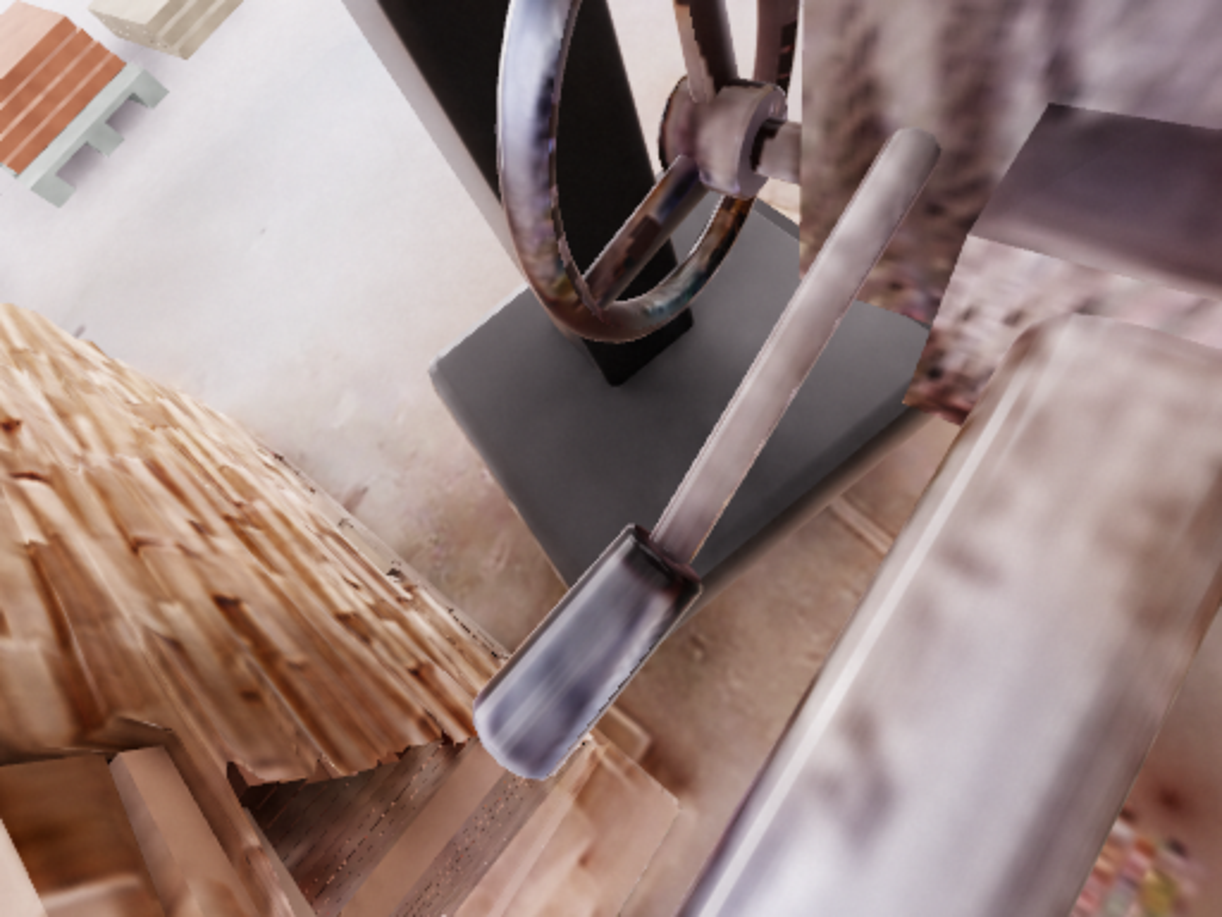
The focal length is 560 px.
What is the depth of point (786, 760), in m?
0.078
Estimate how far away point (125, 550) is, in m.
0.428
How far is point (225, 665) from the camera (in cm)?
37.3
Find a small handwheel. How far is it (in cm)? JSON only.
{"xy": [731, 142], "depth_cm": 16.4}
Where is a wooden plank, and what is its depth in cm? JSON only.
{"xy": [146, 772], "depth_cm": 26.5}
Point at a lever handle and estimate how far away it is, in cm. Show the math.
Position in the image: (528, 703)
Endpoints: (500, 763), (918, 197)
Apparent size = √((918 - 500)² + (763 - 197)²) = 704 px
Real size ≈ 14.5 cm
Depth = focal length × real size / apparent size = 560 × 14.5 / 704 = 11.5 cm
